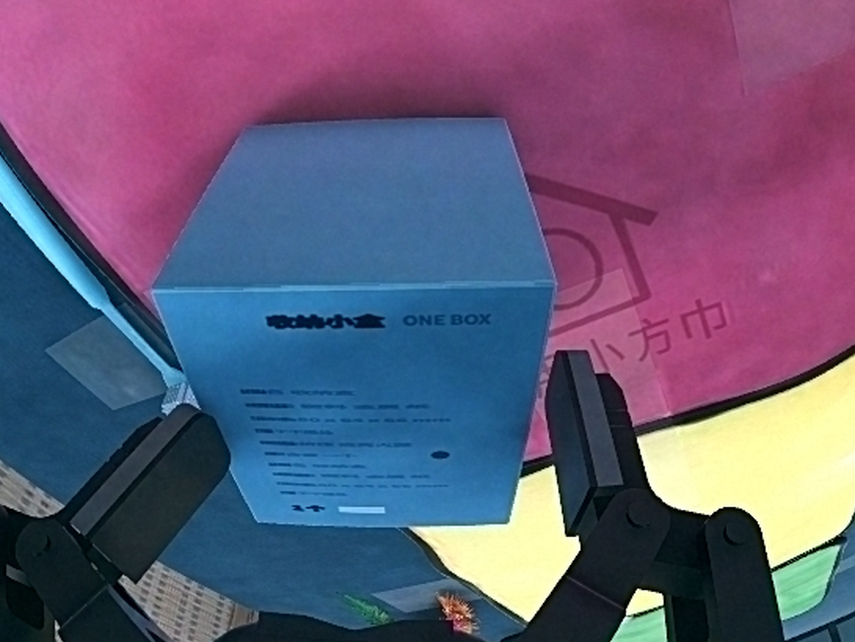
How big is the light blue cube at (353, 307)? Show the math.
Actual size: about 10.5 cm
Edge pixels: (353, 121), (353, 525)
Apparent size = 525 - 121 = 404 px
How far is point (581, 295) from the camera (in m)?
0.189
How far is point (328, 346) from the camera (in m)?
0.100
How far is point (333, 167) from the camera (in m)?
0.125
